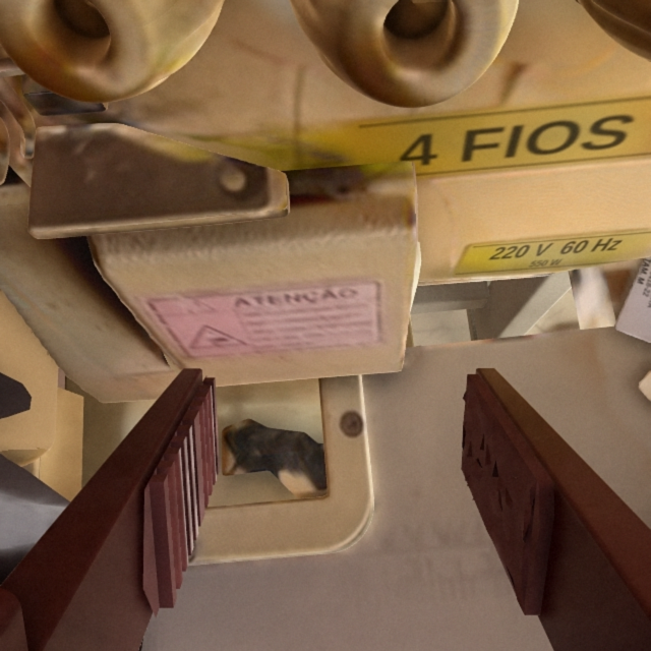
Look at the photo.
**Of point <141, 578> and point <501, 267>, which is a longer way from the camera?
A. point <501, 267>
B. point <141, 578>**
A. point <501, 267>

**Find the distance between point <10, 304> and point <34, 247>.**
0.026 meters

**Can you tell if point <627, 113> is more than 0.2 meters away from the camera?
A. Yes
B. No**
B. No

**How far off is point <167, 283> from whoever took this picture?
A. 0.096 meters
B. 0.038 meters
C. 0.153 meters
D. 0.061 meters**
C. 0.153 meters

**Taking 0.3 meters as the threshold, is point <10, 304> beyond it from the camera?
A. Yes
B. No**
B. No

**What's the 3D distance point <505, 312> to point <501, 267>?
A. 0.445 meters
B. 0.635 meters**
B. 0.635 meters

